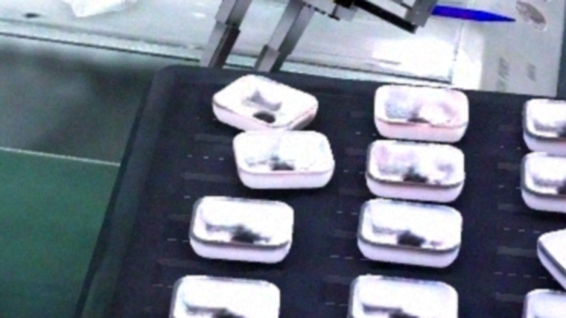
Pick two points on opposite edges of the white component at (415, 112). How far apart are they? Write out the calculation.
Physical size ≈ 4.3 cm
Endpoints: (374, 110), (468, 116)
Size in the image = √((468 - 374)² + (116 - 110)²) = 94 px
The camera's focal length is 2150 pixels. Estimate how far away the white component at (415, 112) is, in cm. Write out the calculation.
Depth = focal length × physical size / size in the image = 2150 × 4.3 / 94 = 98.4 cm
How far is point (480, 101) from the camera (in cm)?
101.4
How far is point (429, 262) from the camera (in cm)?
89.2
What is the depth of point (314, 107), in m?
0.99
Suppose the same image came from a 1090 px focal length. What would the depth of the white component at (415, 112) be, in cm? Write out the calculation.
Depth = focal length × physical size / size in the image = 1090 × 4.3 / 94 = 49.9 cm
